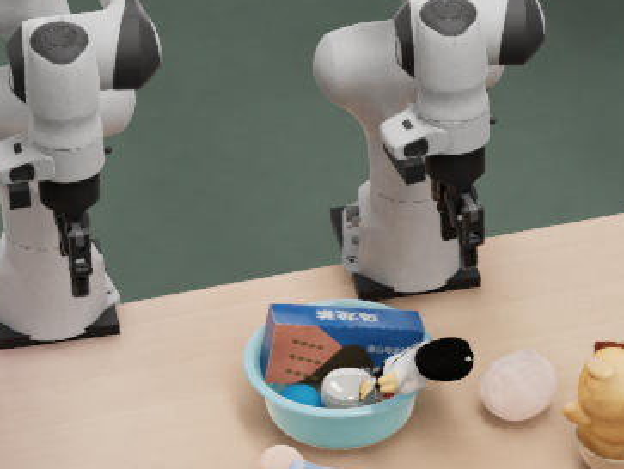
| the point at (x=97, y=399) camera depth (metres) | 4.5 |
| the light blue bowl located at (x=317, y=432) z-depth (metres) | 4.3 |
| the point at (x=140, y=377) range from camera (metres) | 4.5 |
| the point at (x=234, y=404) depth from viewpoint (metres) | 4.5 |
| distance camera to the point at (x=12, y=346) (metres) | 4.6 |
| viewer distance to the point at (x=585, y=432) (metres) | 4.3 |
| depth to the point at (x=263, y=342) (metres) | 4.4 |
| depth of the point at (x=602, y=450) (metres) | 4.3 |
